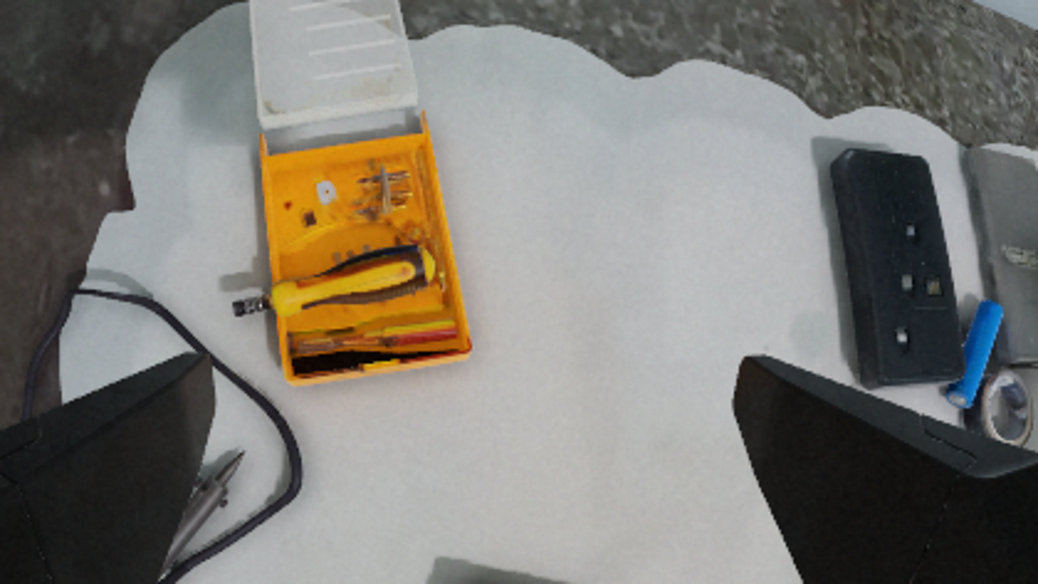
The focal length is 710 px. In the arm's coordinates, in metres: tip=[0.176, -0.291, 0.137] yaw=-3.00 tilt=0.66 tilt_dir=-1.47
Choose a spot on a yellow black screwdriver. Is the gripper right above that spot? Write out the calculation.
Yellow black screwdriver: at (381, 273)
Spot straight below the gripper: (430, 456)
Offset right in the picture ≈ -0.024 m
Offset up in the picture ≈ 0.078 m
Picture right, in the arm's axes = (cos(yaw), sin(yaw)) = (cos(-3.00), sin(-3.00)) = (-0.990, -0.141)
Picture up, in the arm's axes = (-sin(yaw), cos(yaw)) = (0.141, -0.990)
Move = offset right × picture right + offset up × picture up = -0.024 × (-0.990, -0.141) + 0.078 × (0.141, -0.990) = (0.035, -0.074) m
Target = tip + move = (0.176, -0.291) + (0.035, -0.074) = (0.211, -0.365) m
Distance to move = √(0.035² + (-0.074)²) = 0.082 m
Lined up (within 0.02 m)? 0.082 ≥ 0.02, so no
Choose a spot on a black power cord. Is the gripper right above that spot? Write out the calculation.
Black power cord: at (30, 389)
Spot straight below the gripper: (430, 456)
Offset right in the picture ≈ -0.202 m
Offset up in the picture ≈ 0.019 m
Picture right, in the arm's axes = (cos(yaw), sin(yaw)) = (cos(-3.00), sin(-3.00)) = (-0.990, -0.141)
Picture up, in the arm's axes = (-sin(yaw), cos(yaw)) = (0.141, -0.990)
Move = offset right × picture right + offset up × picture up = -0.202 × (-0.990, -0.141) + 0.019 × (0.141, -0.990) = (0.203, 0.010) m
Target = tip + move = (0.176, -0.291) + (0.203, 0.010) = (0.379, -0.281) m
Distance to move = √(0.203² + 0.010²) = 0.203 m
Lined up (within 0.02 m)? 0.203 ≥ 0.02, so no
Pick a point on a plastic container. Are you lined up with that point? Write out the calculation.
Plastic container: at (332, 228)
Spot straight below the gripper: (430, 456)
Offset right in the picture ≈ -0.051 m
Offset up in the picture ≈ 0.111 m
Picture right, in the arm's axes = (cos(yaw), sin(yaw)) = (cos(-3.00), sin(-3.00)) = (-0.990, -0.141)
Picture up, in the arm's axes = (-sin(yaw), cos(yaw)) = (0.141, -0.990)
Move = offset right × picture right + offset up × picture up = -0.051 × (-0.990, -0.141) + 0.111 × (0.141, -0.990) = (0.066, -0.103) m
Target = tip + move = (0.176, -0.291) + (0.066, -0.103) = (0.242, -0.394) m
Distance to move = √(0.066² + (-0.103)²) = 0.122 m
Lined up (within 0.02 m)? 0.122 ≥ 0.02, so no
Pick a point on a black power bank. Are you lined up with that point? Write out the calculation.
Black power bank: at (918, 275)
Spot straight below the gripper: (430, 456)
Offset right in the picture ≈ 0.272 m
Offset up in the picture ≈ 0.084 m
Picture right, in the arm's axes = (cos(yaw), sin(yaw)) = (cos(-3.00), sin(-3.00)) = (-0.990, -0.141)
Picture up, in the arm's axes = (-sin(yaw), cos(yaw)) = (0.141, -0.990)
Move = offset right × picture right + offset up × picture up = 0.272 × (-0.990, -0.141) + 0.084 × (0.141, -0.990) = (-0.257, -0.122) m
Target = tip + move = (0.176, -0.291) + (-0.257, -0.122) = (-0.081, -0.413) m
Distance to move = √((-0.257)² + (-0.122)²) = 0.284 m
Lined up (within 0.02 m)? 0.284 ≥ 0.02, so no
